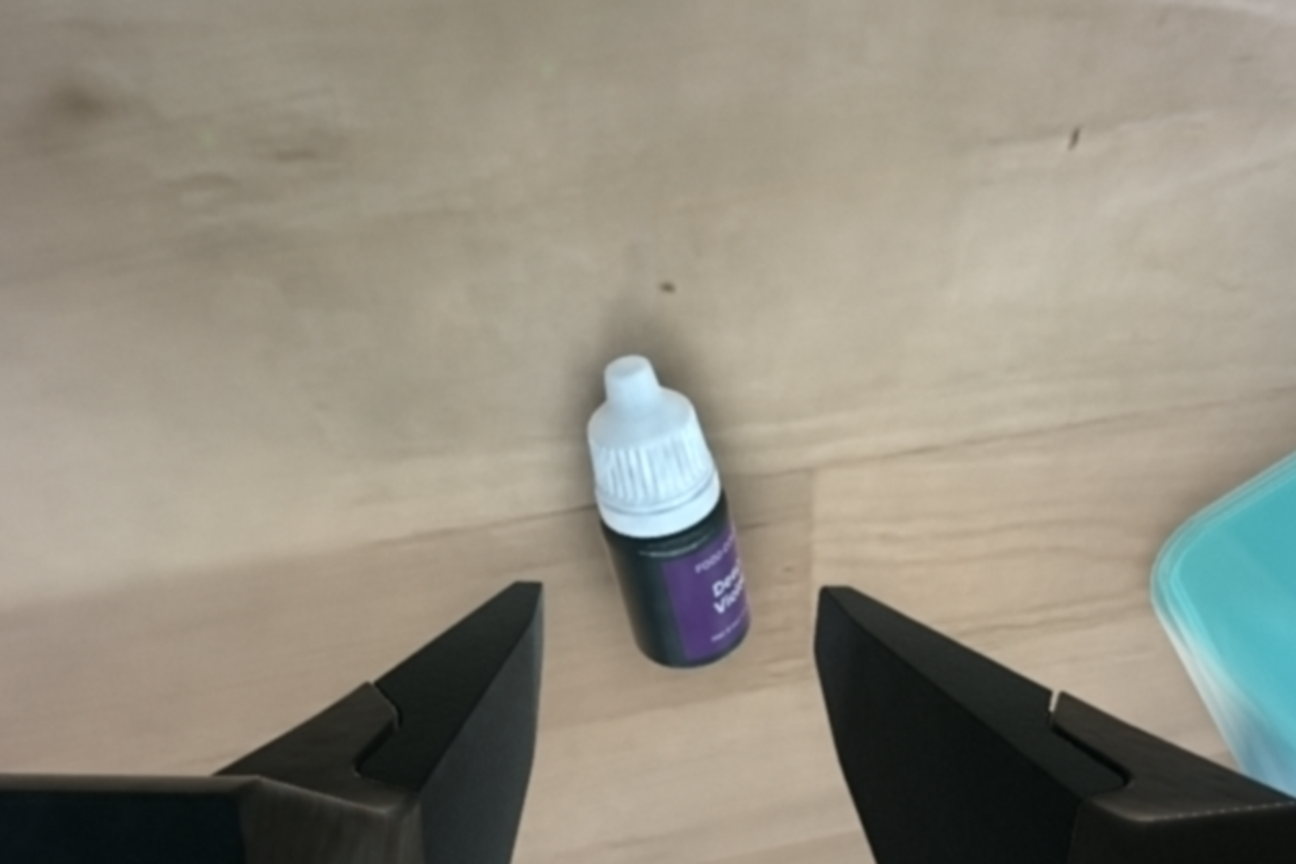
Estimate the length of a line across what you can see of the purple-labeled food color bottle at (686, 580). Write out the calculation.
True size ≈ 1.8 cm
Opposite edges: (621, 597), (741, 567)
Size in the image = √((741 - 621)² + (597 - 567)²) = 124 px
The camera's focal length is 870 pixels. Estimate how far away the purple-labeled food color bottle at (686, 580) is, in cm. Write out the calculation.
Depth = focal length · true size / size in the image = 870 · 1.8 / 124 = 12.6 cm
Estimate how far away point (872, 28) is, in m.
0.105
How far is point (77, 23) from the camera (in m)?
0.092
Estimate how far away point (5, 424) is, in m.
0.112
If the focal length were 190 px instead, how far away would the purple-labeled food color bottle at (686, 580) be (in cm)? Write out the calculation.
Depth = focal length · true size / size in the image = 190 · 1.8 / 124 = 2.8 cm
